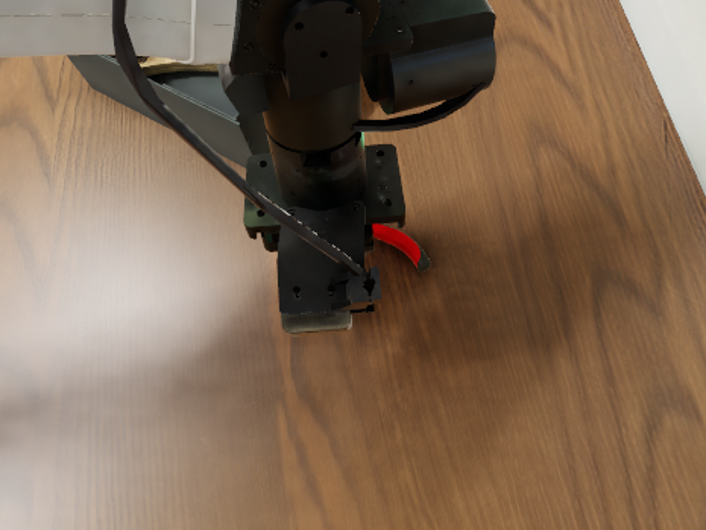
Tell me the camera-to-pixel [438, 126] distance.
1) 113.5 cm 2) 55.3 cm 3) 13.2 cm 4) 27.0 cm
2
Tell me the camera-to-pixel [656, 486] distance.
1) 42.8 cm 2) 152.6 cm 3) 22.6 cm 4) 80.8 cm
1
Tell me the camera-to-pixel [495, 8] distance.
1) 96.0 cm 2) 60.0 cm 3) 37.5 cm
2
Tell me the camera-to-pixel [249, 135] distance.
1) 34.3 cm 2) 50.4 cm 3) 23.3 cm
2
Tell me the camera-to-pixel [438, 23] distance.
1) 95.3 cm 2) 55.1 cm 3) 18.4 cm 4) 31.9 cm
4
